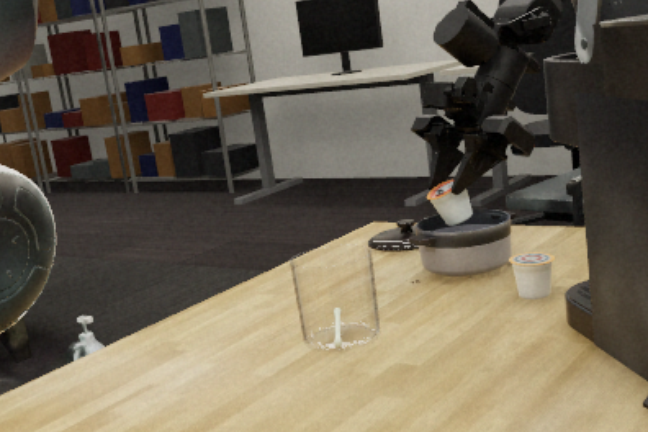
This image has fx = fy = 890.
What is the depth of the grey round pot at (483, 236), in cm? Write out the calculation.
True span: about 13.1 cm
Opposite edges: (409, 243), (511, 243)
Span in the image = 511 - 409 = 102 px
Distance = focal length * true span / span in the image = 890 * 13.1 / 102 = 114.3 cm
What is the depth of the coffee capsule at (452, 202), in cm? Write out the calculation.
True span: about 5.9 cm
Opposite edges: (439, 185), (466, 219)
Span in the image = sqrt((466 - 439)^2 + (219 - 185)^2) = 43 px
Distance = focal length * true span / span in the image = 890 * 5.9 / 43 = 122.1 cm
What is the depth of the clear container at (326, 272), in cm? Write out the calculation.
True span: about 8.4 cm
Opposite edges: (298, 304), (376, 291)
Span in the image = sqrt((376 - 298)^2 + (304 - 291)^2) = 79 px
Distance = focal length * true span / span in the image = 890 * 8.4 / 79 = 94.6 cm
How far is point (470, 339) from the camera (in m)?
0.914
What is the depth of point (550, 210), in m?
1.439
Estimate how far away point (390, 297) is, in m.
1.090
